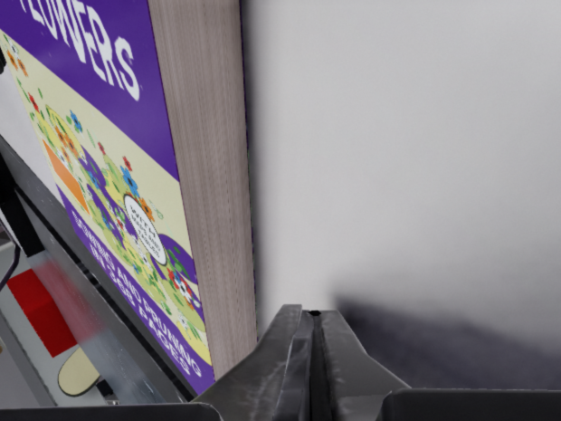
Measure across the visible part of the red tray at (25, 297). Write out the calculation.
True size: about 15.2 cm
Edges: (19, 273), (65, 351)
Size in the image = sqrt((65 - 19)^2 + (351 - 273)^2) = 91 px
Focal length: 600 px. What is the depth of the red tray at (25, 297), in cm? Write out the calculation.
Distance = focal length * true size / size in the image = 600 * 15.2 / 91 = 100.2 cm
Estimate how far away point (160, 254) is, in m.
0.181
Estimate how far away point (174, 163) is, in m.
0.130
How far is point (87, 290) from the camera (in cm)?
53.0
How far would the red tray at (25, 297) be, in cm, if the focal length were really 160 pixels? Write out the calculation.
Distance = focal length * true size / size in the image = 160 * 15.2 / 91 = 26.7 cm
